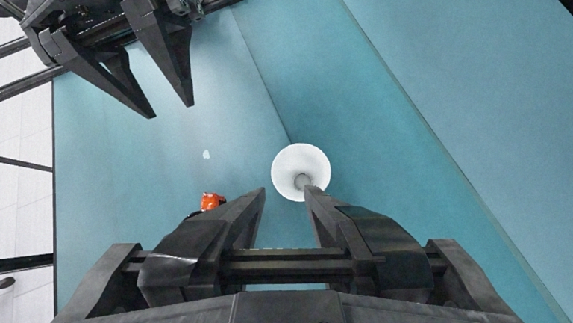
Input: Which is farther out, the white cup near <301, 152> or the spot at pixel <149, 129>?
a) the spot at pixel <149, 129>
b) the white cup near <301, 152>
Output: a)
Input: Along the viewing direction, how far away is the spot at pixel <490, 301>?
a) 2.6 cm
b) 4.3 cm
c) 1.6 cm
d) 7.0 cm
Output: d)
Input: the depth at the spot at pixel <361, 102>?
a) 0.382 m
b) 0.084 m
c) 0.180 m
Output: a)
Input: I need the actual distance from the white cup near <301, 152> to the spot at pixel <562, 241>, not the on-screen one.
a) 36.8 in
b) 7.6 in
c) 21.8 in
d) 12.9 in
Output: d)
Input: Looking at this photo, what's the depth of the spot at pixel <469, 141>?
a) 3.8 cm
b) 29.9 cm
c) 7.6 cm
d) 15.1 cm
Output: b)
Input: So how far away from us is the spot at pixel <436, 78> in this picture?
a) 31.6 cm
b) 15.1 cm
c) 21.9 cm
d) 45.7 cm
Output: a)
